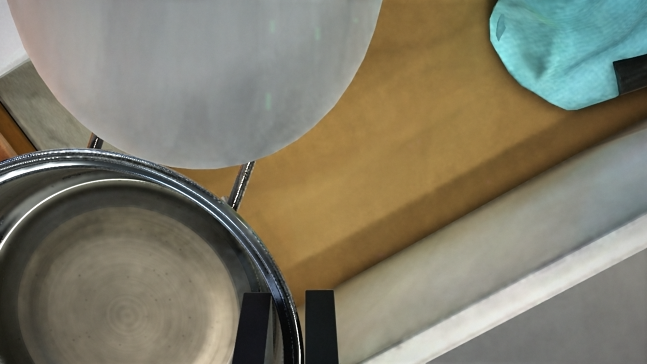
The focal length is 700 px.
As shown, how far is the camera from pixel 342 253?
0.315 meters

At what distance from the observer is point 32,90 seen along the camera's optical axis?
0.789ft

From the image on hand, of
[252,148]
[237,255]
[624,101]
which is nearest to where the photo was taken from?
[252,148]

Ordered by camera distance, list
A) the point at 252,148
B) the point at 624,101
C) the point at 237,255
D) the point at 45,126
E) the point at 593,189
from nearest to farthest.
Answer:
the point at 252,148 → the point at 237,255 → the point at 45,126 → the point at 593,189 → the point at 624,101

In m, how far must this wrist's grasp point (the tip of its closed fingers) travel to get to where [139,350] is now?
0.046

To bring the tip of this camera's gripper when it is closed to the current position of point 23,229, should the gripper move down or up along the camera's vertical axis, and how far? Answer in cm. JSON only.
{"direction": "up", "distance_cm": 2.4}

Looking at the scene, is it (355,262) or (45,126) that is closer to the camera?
(45,126)

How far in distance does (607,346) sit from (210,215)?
33.49 inches

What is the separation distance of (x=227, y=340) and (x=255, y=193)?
12.3 cm

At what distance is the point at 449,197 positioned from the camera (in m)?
0.309

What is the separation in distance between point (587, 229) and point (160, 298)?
0.152 m

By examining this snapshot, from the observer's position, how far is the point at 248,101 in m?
0.053

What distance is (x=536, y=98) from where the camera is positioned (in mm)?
298

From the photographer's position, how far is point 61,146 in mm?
239

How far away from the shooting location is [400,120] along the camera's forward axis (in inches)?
11.84

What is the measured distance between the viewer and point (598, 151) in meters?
0.297

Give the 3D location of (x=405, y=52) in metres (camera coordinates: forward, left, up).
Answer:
(0.294, -0.034, 0.054)

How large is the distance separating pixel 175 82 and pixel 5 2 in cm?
17.6

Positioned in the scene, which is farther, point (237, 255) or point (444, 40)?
point (444, 40)

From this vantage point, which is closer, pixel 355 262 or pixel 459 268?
pixel 459 268

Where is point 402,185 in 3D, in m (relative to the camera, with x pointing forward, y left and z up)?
(0.307, -0.034, -0.001)

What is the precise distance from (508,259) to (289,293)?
13.0cm

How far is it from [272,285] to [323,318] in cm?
1.4

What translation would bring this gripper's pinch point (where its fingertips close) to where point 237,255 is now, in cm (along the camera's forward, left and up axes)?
(1.0, 1.4, 1.8)

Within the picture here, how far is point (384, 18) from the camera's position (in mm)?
292

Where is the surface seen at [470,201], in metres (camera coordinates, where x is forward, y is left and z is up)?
(0.310, -0.065, -0.009)

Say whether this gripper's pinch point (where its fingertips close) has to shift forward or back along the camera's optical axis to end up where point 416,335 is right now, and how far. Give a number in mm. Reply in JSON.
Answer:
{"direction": "forward", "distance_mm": 75}
